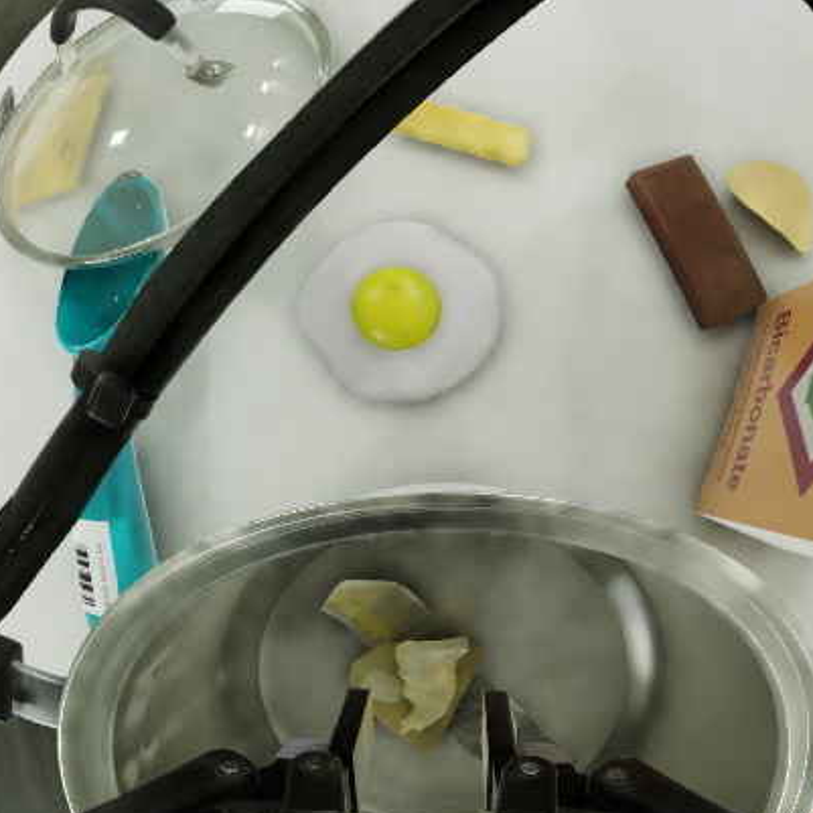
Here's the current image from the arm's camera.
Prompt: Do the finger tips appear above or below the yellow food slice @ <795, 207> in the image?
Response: below

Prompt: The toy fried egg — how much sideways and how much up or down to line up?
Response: left: 0.6 cm, then up: 11.7 cm

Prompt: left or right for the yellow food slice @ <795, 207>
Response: right

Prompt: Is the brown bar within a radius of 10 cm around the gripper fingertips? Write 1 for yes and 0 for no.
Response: 0

